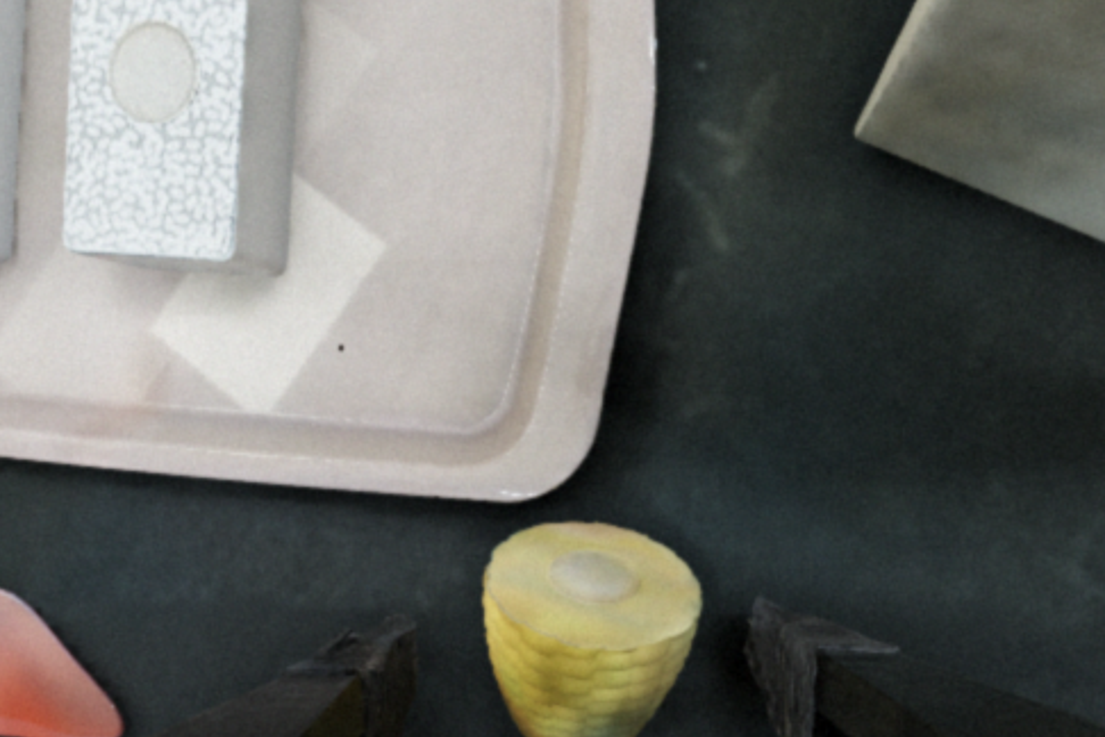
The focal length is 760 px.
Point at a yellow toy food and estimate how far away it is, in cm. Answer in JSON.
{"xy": [578, 610], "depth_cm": 12.6}
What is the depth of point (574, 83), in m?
0.147
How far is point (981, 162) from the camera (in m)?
0.128
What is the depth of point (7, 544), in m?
0.180
